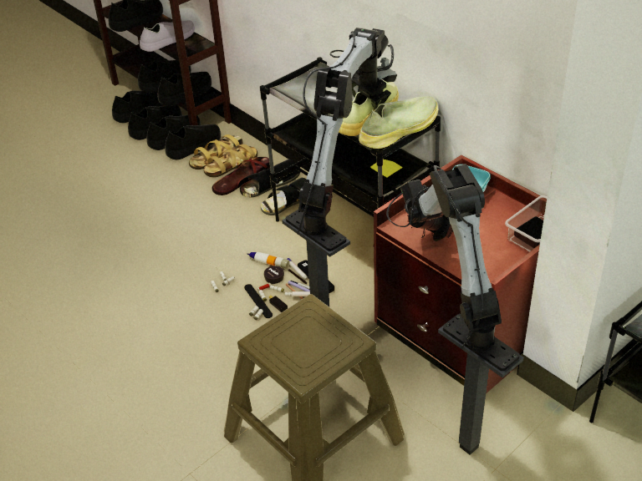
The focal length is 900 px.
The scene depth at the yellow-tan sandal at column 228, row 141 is 3.7 m.
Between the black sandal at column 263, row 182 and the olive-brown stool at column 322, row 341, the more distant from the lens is the black sandal.
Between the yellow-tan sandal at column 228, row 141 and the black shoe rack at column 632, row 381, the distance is 1.9 m.
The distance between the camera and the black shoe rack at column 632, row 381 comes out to 2.4 m.
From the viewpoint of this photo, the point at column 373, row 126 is 2.6 m away.
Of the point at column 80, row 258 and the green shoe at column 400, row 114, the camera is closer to the green shoe at column 400, row 114.
